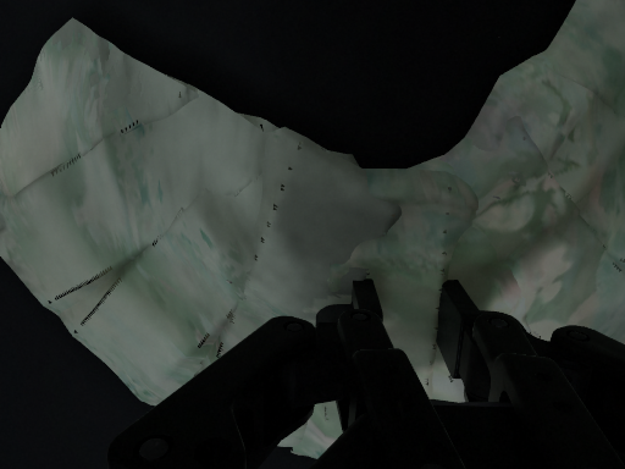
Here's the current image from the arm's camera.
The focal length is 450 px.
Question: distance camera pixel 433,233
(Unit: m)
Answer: 0.150 m

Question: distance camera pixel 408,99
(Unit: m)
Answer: 0.163 m

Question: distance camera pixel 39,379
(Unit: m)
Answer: 0.198 m

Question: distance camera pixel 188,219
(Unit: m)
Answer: 0.154 m

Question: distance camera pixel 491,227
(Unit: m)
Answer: 0.157 m

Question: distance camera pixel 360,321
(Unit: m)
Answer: 0.120 m

